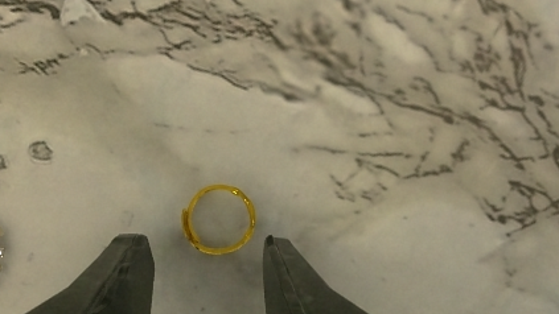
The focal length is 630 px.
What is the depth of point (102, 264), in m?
0.124
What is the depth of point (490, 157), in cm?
16.6
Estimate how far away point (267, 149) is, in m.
0.165
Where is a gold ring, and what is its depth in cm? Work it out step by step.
Location: (249, 205)
Opposite edges: (191, 244), (245, 196)
Apparent size = sqrt((245 - 191)**2 + (244 - 196)**2) = 72 px
Actual size ~ 2.0 cm
Distance = focal length * actual size / apparent size = 630 * 2.0 / 72 = 17.5 cm
